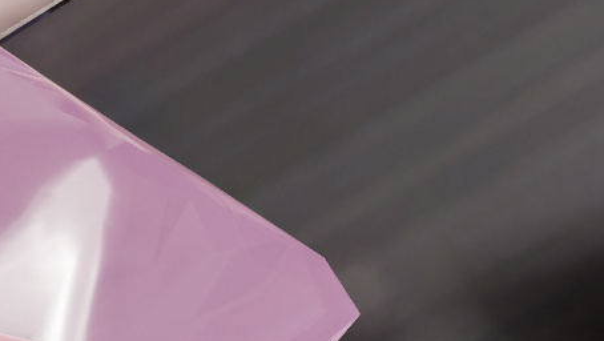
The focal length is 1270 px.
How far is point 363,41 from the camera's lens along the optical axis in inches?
8.54

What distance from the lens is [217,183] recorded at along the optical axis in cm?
21.7

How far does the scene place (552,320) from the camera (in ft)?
0.694

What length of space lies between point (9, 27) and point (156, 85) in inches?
1.26

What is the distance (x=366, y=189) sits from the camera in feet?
0.707

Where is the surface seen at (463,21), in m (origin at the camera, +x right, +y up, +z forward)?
(0.027, 0.025, 0.216)

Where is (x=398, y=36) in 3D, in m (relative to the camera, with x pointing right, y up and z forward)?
(0.016, 0.023, 0.217)

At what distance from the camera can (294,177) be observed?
0.710 feet

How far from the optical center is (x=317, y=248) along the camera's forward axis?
8.48 inches

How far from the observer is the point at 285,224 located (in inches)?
8.51

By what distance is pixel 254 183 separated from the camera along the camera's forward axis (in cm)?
21.7

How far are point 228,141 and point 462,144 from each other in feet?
0.131

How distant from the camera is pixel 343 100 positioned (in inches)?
8.53

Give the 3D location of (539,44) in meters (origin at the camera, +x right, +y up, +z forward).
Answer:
(0.040, 0.021, 0.215)
